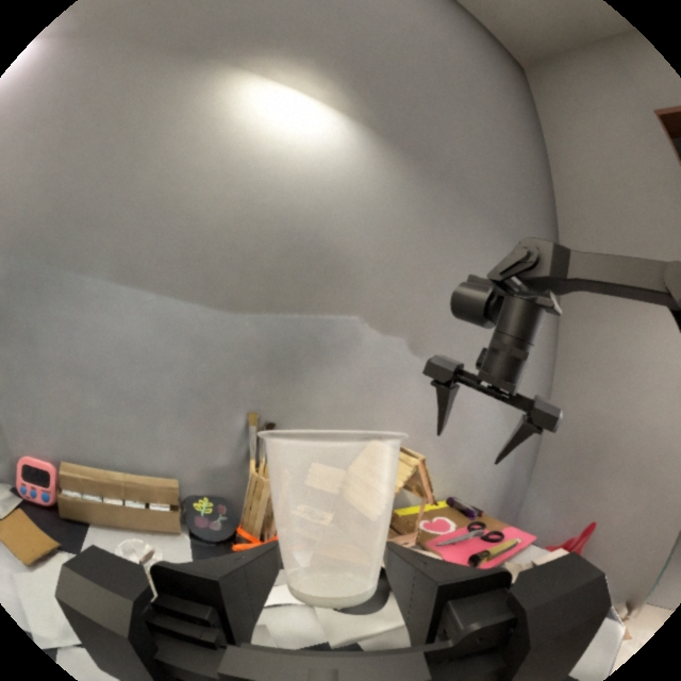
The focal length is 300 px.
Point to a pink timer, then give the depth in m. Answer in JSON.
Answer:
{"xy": [43, 484], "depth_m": 0.212}

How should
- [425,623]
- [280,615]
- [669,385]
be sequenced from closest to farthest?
[425,623]
[280,615]
[669,385]

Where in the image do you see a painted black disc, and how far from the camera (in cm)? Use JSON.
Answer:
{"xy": [225, 520], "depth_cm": 34.5}

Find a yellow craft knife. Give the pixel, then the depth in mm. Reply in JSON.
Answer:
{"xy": [510, 545], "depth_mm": 370}

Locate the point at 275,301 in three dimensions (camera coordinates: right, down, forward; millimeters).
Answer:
(-93, -55, 413)

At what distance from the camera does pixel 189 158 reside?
1.097 ft

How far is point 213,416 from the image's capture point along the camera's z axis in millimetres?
371

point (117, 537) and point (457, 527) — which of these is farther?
point (457, 527)

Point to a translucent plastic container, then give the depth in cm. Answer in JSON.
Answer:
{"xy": [345, 490], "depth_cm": 10.8}

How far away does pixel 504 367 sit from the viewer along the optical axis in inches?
12.06

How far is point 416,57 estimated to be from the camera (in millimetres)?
570

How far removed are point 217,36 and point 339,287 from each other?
1.871ft

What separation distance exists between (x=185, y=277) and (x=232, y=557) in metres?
0.347

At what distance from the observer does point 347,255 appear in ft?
1.542

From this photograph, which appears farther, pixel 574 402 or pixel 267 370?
pixel 574 402

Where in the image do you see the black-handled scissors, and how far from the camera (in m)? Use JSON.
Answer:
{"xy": [474, 530], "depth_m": 0.441}

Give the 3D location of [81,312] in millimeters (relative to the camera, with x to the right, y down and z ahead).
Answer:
(-332, -36, 277)

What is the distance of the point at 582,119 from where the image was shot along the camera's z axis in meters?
0.842

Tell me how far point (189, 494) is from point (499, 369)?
17.56 inches

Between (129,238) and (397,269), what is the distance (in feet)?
1.442

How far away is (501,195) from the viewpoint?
2.411 feet

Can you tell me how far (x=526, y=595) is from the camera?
51 millimetres
